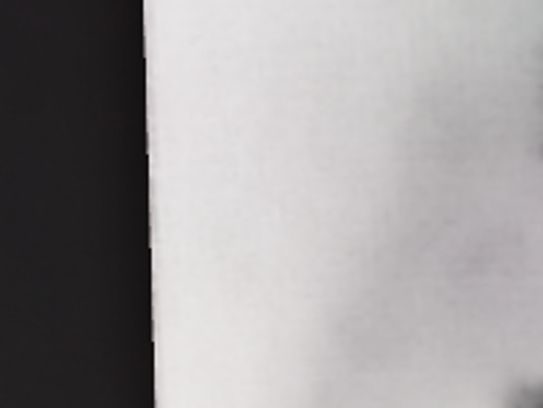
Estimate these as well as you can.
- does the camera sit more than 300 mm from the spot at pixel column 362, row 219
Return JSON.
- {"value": false}
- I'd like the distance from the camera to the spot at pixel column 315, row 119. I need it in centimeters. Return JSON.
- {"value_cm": 17.7}
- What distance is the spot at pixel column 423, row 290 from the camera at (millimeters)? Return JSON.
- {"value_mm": 183}
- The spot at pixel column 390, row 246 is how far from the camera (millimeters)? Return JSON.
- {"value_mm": 181}
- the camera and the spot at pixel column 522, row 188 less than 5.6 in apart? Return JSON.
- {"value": false}
